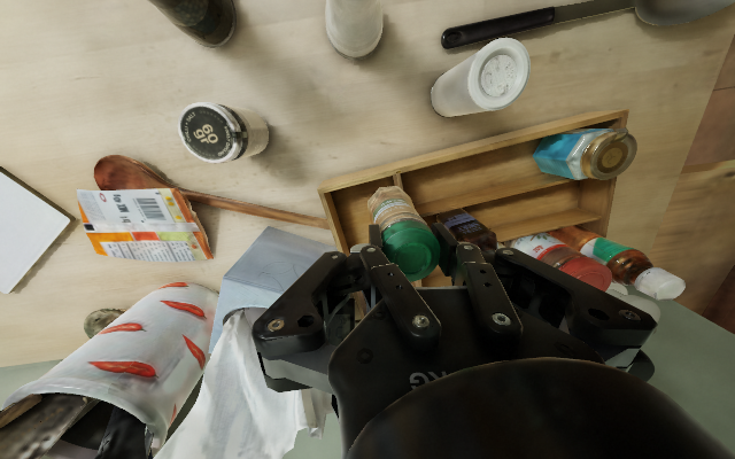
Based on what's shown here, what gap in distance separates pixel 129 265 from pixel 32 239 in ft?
0.388

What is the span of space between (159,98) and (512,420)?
0.408 meters

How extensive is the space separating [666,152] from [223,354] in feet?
2.002

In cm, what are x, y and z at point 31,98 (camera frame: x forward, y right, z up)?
(27.3, -39.4, 15.4)

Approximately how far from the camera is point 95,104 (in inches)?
10.95

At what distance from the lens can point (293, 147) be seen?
30.6 centimetres

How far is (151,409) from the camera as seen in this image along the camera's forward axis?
0.790 feet

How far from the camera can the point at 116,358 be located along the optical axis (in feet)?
0.818

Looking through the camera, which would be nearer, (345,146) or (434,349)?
(434,349)

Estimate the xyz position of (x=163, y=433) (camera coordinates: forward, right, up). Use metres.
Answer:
(0.253, -0.222, -0.222)

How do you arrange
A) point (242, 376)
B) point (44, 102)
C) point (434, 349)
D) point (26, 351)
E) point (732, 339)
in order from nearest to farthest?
point (434, 349)
point (242, 376)
point (44, 102)
point (732, 339)
point (26, 351)

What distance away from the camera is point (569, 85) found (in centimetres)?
29.0

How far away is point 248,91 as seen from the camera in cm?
27.9

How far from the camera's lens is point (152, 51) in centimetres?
26.0

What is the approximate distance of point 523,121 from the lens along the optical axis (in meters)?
0.304

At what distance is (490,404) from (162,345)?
38.1 centimetres

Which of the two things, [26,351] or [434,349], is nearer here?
[434,349]

